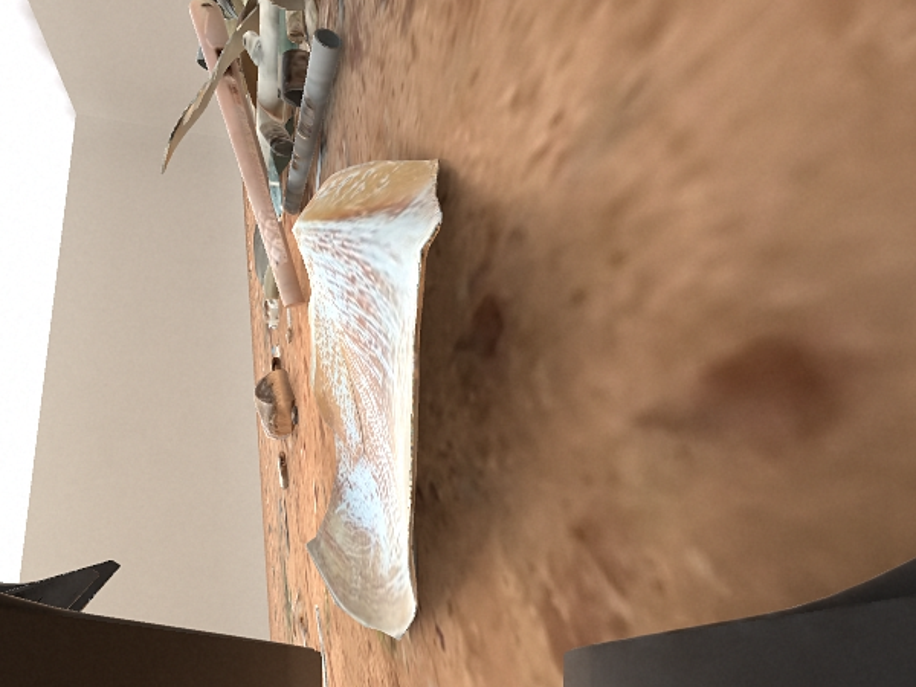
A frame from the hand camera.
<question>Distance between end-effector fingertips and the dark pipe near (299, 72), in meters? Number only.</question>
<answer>0.440</answer>
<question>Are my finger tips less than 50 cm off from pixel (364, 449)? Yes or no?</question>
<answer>yes</answer>
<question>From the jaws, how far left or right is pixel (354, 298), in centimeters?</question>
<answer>4.4 to the left</answer>
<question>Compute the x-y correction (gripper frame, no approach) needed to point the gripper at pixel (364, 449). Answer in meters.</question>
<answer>0.062 to the left and 0.025 down</answer>
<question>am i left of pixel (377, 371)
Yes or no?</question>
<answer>no</answer>
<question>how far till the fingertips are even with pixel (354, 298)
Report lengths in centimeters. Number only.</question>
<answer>11.6</answer>
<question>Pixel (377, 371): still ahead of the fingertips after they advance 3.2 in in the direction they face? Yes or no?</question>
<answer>yes</answer>
